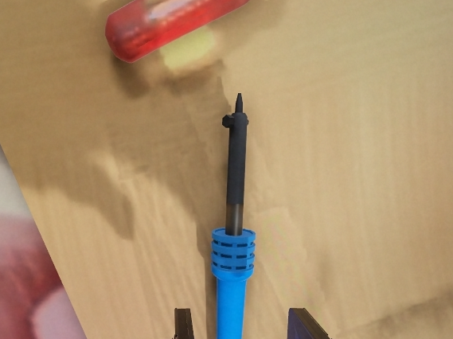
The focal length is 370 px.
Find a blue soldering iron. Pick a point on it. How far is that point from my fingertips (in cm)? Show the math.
Where the fingertips would meet: at (238, 327), depth ≈ 16.4 cm
Blue soldering iron: at (224, 255), depth ≈ 19.4 cm
Forward = object depth - fingertip depth = 19.4 - 16.4 = 3.0 cm
Right of the fingertips ≈ -0.1 cm
Down from the fingertips ≈ -3.0 cm
Total distance = √(forward² + right² + down²) = √(3.0² + (-0.1)² + (-3.0)²) = 4.2 cm
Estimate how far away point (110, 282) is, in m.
0.220
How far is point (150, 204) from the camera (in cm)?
21.2
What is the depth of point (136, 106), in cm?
20.4
